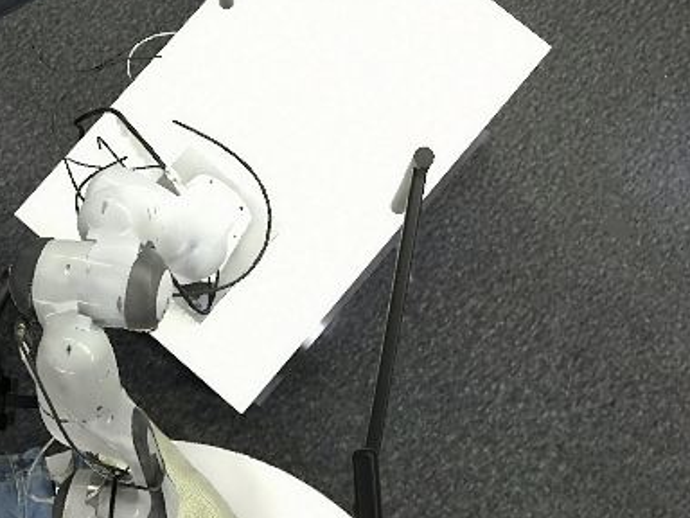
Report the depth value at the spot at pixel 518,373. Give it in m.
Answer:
2.84m.
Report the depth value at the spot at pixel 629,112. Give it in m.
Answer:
2.95m.
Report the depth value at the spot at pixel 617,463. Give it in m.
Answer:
2.82m.
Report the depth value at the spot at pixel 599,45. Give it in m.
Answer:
2.97m.
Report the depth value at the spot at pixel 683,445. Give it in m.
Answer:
2.84m.
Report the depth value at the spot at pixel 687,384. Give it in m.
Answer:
2.86m.
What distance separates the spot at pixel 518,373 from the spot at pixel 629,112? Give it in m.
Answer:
0.78m.
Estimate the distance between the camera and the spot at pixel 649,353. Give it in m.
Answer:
2.86m.
